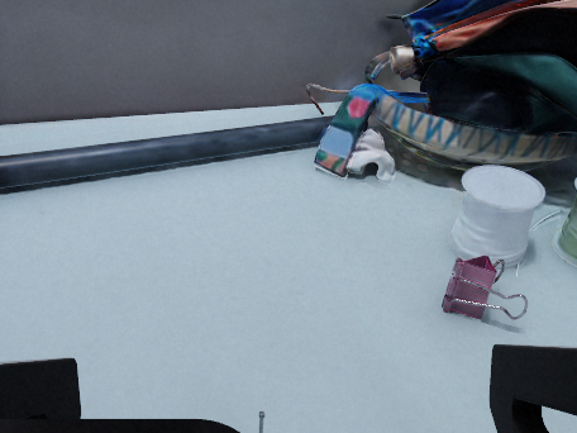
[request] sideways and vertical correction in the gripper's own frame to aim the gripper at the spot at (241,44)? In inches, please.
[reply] left: 2.4, up: 4.4
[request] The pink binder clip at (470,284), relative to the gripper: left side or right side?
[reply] right
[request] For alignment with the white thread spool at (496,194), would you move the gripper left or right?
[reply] right
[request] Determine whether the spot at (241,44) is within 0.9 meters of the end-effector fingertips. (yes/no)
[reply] Yes.
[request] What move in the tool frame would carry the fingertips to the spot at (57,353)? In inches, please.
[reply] left: 4.6, down: 2.1, forward: 5.5
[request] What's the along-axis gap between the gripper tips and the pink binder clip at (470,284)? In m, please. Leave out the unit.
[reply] 0.179
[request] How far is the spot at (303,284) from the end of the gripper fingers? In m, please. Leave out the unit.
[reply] 0.204
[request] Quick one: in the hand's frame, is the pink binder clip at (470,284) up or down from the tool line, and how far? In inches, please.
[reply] down: 1.2
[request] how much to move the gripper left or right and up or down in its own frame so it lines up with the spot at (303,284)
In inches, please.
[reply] left: 0.1, down: 1.5
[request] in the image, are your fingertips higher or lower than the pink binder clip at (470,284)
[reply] Lower.
